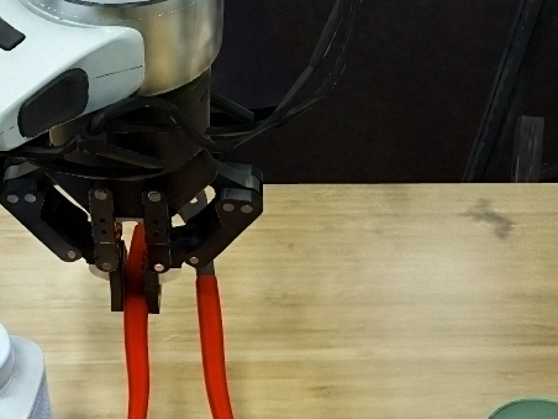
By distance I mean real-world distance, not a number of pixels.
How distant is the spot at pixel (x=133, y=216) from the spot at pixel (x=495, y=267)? 12.4 inches
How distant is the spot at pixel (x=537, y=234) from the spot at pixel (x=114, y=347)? 12.4 inches
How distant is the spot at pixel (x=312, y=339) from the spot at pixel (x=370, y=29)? 61.2 inches
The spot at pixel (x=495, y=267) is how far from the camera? 28.8 inches
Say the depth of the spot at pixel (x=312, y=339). 26.8 inches
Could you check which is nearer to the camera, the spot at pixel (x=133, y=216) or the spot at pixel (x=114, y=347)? The spot at pixel (x=133, y=216)
